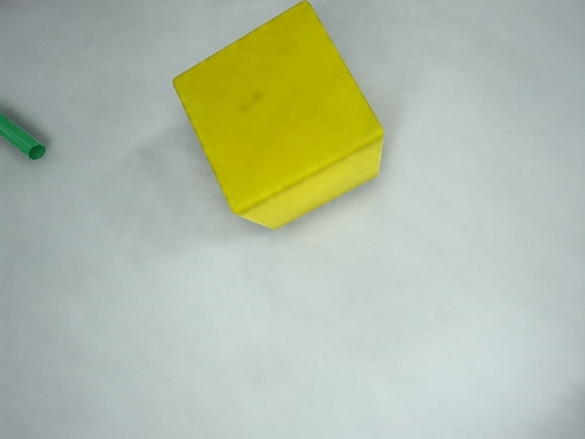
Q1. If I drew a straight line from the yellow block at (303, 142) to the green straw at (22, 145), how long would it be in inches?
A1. 5.9

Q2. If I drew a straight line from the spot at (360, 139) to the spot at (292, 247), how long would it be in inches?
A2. 2.5

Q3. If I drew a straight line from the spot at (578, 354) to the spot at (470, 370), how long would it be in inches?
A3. 1.4

